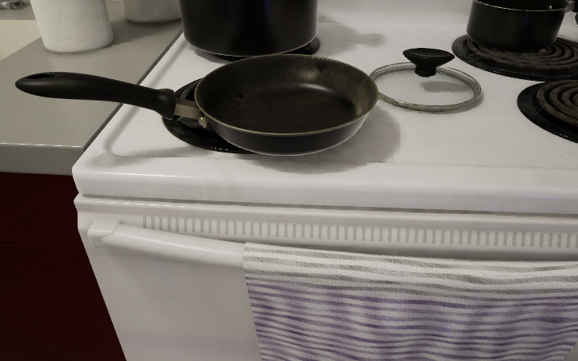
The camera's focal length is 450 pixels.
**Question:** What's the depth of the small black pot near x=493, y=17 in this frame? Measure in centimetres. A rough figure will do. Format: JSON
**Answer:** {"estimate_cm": 68}

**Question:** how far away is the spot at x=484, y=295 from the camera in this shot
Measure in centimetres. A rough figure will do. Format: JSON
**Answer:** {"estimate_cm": 40}

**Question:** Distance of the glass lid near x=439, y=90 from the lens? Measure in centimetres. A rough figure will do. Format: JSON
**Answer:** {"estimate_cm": 56}

